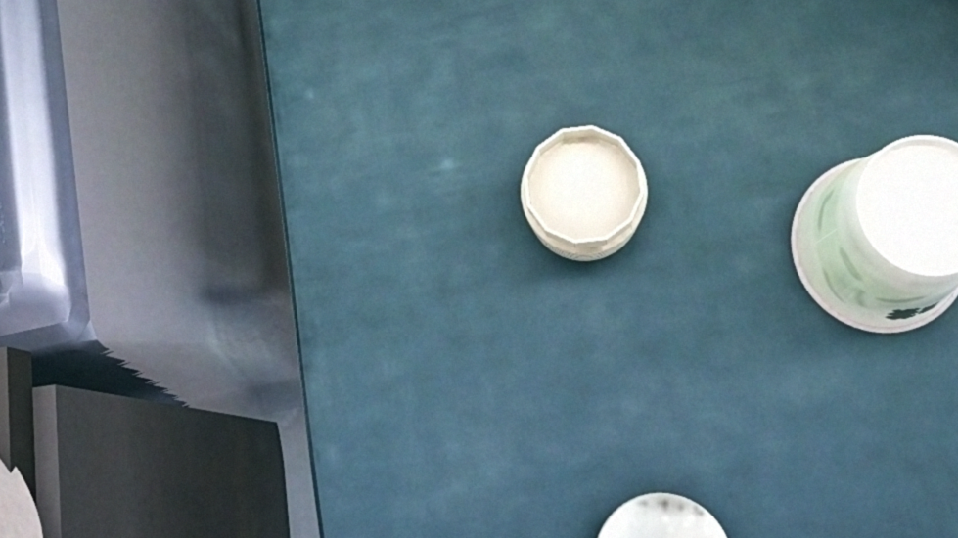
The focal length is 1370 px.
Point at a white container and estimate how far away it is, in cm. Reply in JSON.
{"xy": [590, 208], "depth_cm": 55.0}
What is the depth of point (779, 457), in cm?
55.1
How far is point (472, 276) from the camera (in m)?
0.578
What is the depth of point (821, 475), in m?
0.548
